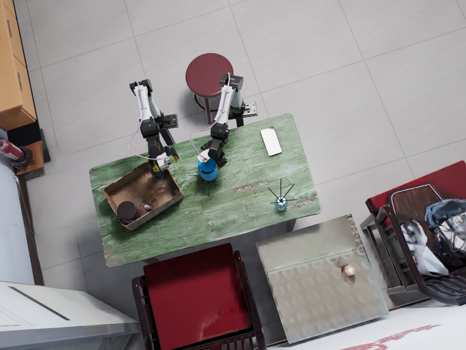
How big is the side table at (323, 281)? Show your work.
Actual size ≈ 56.9 cm
Opposite edges: (305, 227), (339, 329)
Apparent size = √((339 − 305)² + (329 − 227)²) = 108 px
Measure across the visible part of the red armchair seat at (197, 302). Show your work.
Actual size ≈ 50.3 cm
Opposite edges: (184, 254), (207, 339)
Apparent size = √((207 − 184)² + (339 − 254)²) = 88 px
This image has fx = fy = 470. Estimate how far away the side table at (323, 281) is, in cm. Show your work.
Distance = focal length × actual size ÷ apparent size = 470 × 56.9 ÷ 108 = 247.6 cm
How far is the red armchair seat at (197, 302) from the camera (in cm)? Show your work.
Distance = focal length × actual size ÷ apparent size = 470 × 50.3 ÷ 88 = 268.6 cm
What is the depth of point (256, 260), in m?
3.208
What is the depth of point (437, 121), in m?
3.290
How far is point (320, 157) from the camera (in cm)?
332.8
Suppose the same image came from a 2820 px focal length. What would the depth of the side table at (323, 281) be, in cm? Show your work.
Distance = focal length × actual size ÷ apparent size = 2820 × 56.9 ÷ 108 = 1485.7 cm
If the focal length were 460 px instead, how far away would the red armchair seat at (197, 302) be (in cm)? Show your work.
Distance = focal length × actual size ÷ apparent size = 460 × 50.3 ÷ 88 = 262.9 cm
